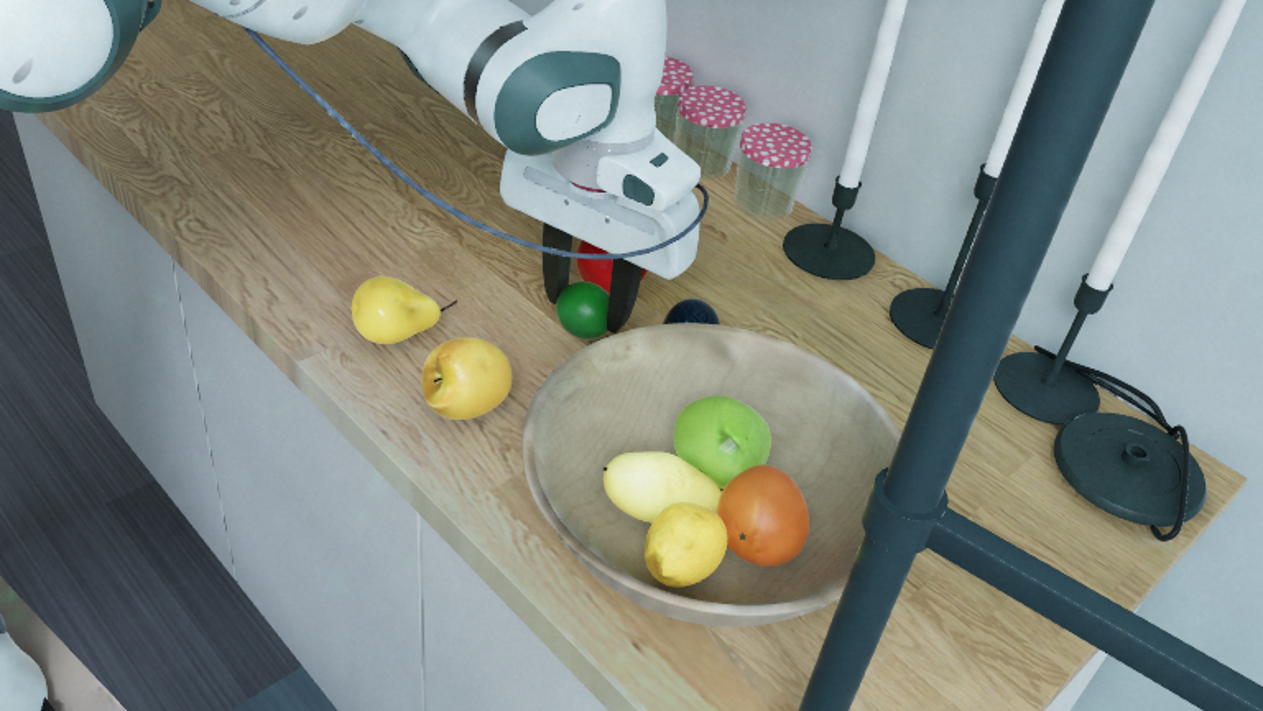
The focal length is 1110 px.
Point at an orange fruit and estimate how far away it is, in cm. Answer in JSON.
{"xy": [772, 504], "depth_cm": 89.0}
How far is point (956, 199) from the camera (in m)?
1.236
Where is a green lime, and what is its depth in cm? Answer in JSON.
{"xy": [574, 306], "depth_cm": 108.3}
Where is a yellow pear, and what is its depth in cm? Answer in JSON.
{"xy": [402, 313], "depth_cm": 108.8}
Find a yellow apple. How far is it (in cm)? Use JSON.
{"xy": [448, 372], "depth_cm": 100.4}
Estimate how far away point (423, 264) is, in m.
1.228
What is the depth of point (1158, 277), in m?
1.097
